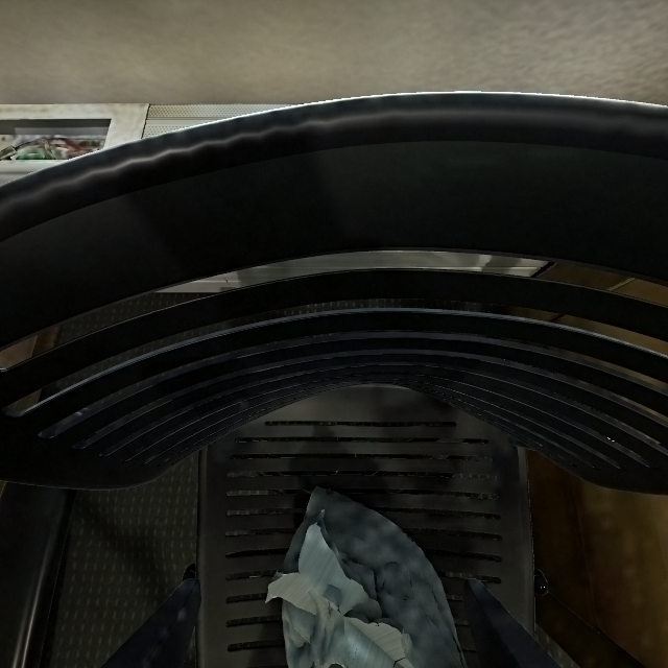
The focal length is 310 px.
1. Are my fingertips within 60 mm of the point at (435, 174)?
No.
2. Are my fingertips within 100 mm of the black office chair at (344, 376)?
No.
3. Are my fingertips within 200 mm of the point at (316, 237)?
Yes.
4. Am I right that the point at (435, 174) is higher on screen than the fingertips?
Yes.
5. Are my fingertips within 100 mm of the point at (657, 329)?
No.
